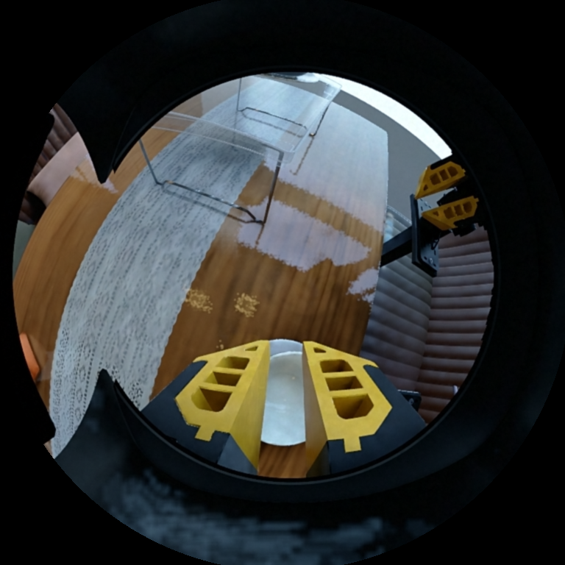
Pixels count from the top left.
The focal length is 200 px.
- the clear acrylic stand @ (271,116) sideways correction: left: 2.0 cm
- pixel (242,165) sideways correction: left: 8.4 cm
- pixel (364,174) sideways correction: right: 16.7 cm
- pixel (166,235) sideways correction: left: 17.4 cm
- the clear acrylic stand @ (271,116) forward separation from the jaw tips along the gripper's axis: 15.2 cm
- tool-frame up/down offset to the clear acrylic stand @ (271,116): up: 15.8 cm
- forward distance from fingertips along the gripper's axis to pixel (364,174): 38.1 cm
- forward gap from fingertips along the gripper's axis to pixel (242,165): 29.1 cm
